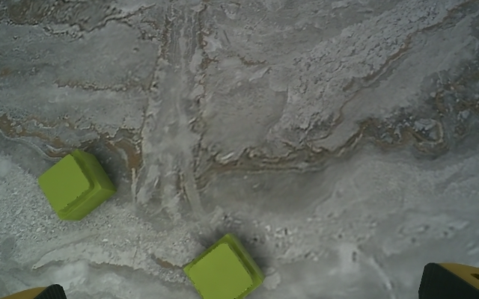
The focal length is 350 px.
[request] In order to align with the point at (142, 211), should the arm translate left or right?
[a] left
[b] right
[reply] [a]
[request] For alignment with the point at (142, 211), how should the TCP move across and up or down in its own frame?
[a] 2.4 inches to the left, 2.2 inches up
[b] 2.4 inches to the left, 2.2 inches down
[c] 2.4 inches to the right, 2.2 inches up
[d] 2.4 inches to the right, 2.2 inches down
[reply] [b]
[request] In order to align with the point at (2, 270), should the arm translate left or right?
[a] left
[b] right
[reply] [a]
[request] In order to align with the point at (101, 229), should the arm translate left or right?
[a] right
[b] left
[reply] [b]
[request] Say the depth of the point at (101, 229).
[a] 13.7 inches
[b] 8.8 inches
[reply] [b]
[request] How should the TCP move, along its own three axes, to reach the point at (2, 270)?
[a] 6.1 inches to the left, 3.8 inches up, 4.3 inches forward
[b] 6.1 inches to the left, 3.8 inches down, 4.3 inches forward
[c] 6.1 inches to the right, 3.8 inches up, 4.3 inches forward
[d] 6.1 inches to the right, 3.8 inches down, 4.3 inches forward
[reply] [b]
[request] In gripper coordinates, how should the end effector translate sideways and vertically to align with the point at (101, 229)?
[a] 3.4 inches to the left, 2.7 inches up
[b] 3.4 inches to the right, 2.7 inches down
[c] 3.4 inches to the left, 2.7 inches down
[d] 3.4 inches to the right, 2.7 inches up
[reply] [c]
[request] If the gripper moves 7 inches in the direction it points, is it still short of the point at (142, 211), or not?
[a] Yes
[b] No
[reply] [b]
